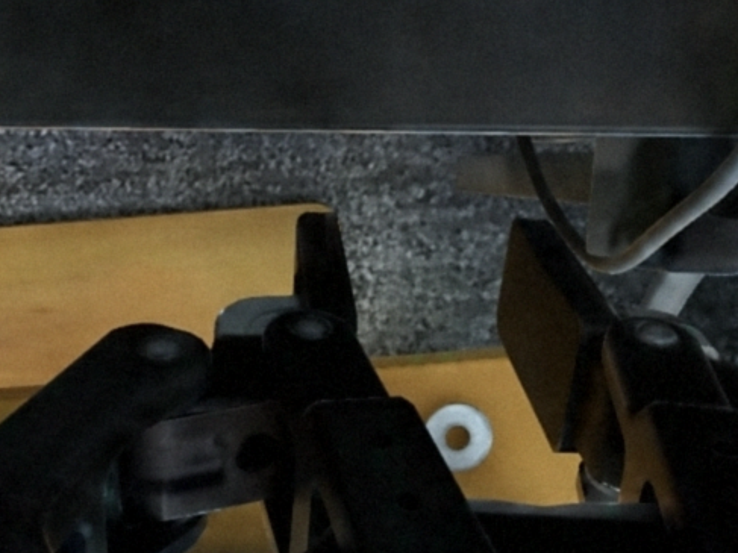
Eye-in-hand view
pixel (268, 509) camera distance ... 0.131 m
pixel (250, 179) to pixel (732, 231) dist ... 0.712 m
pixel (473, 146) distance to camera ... 0.979 m
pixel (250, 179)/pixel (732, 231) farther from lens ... pixel (250, 179)
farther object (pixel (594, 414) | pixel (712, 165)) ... pixel (712, 165)
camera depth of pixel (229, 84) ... 0.198 m
